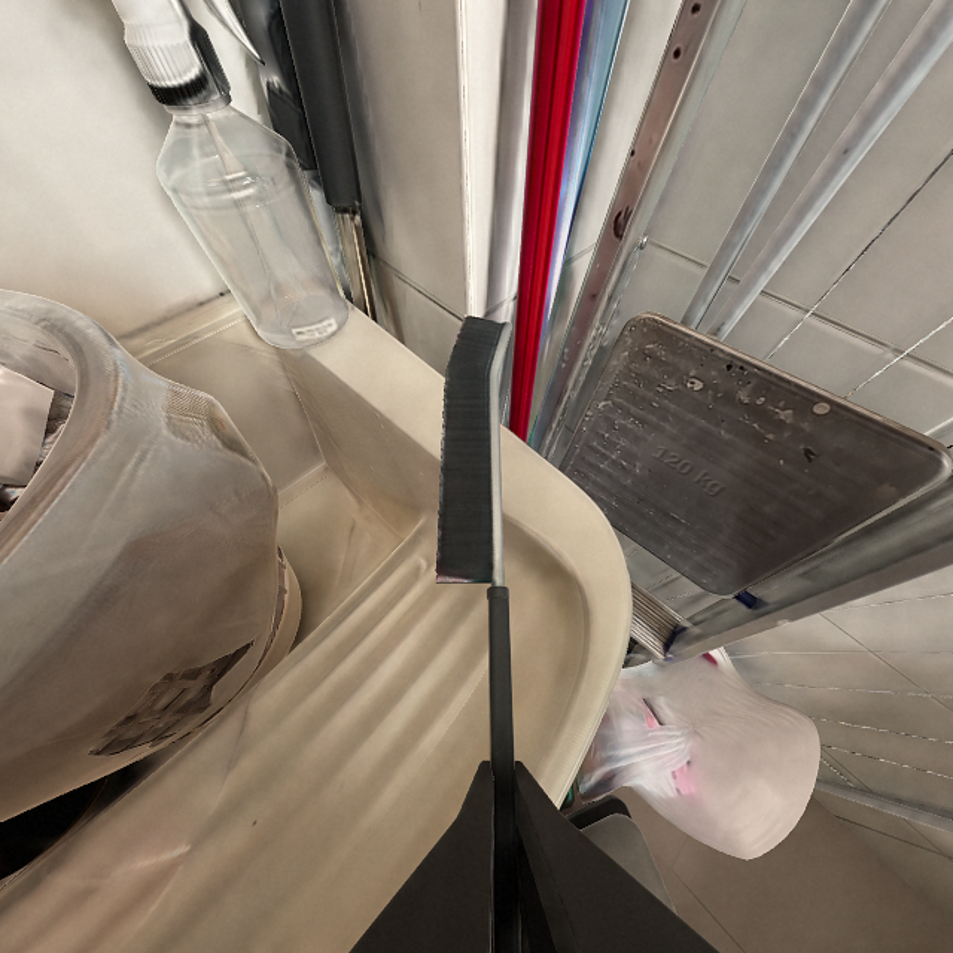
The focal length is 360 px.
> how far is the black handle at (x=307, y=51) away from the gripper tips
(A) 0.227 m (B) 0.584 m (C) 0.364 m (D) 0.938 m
(C)
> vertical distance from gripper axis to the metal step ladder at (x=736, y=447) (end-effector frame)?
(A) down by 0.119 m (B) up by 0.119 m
(B)
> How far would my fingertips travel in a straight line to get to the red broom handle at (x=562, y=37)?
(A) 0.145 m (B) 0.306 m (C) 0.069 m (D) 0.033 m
(B)
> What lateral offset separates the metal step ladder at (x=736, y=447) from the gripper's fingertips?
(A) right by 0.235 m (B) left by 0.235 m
(A)
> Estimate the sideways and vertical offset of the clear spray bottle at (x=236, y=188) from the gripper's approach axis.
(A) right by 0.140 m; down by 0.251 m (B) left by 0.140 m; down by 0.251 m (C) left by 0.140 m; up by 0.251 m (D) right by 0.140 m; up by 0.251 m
(C)
